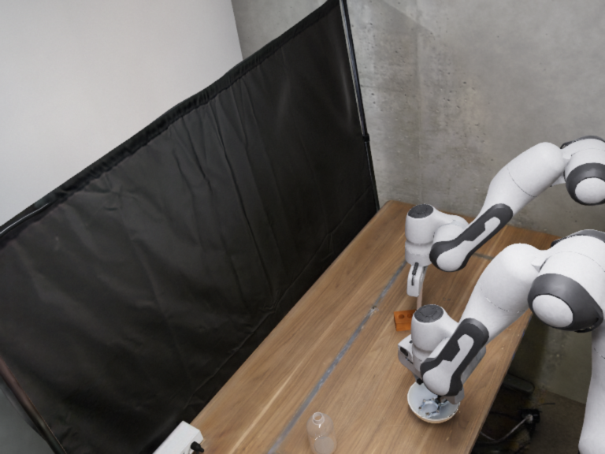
**Question:** Tell me the distance from the viewpoint to the clear bottle at (318, 437). Report lengths in m. Format: JSON
**Answer:** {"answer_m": 1.41}

**Question:** Pixel (250, 112) is how far from the camera in m? Format: JSON
**Answer:** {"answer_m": 1.58}

**Question:** Determine whether pixel (63, 102) is positioned at a distance of less than 3.6 meters from the camera. Format: JSON
**Answer:** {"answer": true}

